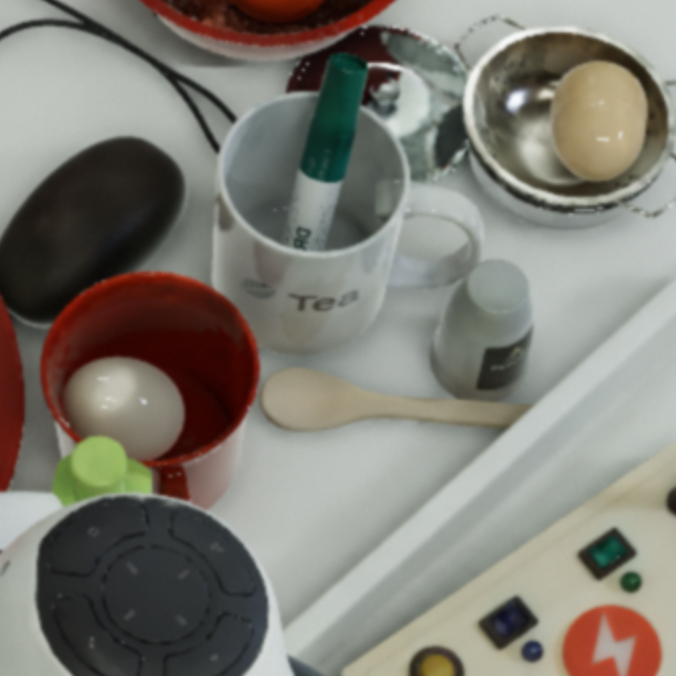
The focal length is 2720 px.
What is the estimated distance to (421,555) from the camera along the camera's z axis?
3.832ft

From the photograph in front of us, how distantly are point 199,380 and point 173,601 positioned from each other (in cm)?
43.8

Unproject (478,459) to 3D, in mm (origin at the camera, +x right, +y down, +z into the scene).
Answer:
(61, 53, 1183)

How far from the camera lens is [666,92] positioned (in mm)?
1274

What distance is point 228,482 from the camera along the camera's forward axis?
1.191 metres

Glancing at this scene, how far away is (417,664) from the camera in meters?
1.133

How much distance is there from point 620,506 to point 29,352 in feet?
0.897

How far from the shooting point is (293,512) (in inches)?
47.22

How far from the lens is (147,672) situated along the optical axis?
769mm

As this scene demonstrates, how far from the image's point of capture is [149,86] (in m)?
1.296

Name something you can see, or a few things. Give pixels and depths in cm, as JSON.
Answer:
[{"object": "brown egg", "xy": [618, 116], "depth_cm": 124.4}, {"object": "grey tapered container", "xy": [474, 325], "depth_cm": 118.3}]

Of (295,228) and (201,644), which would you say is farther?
(295,228)

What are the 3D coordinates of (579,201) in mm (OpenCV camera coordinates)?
(110, -62, 1239)

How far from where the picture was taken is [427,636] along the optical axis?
1140 mm

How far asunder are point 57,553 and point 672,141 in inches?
21.73

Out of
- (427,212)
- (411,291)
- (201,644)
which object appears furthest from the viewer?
(411,291)

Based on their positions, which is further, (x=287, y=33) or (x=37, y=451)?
(x=287, y=33)

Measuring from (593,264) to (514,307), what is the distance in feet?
0.346
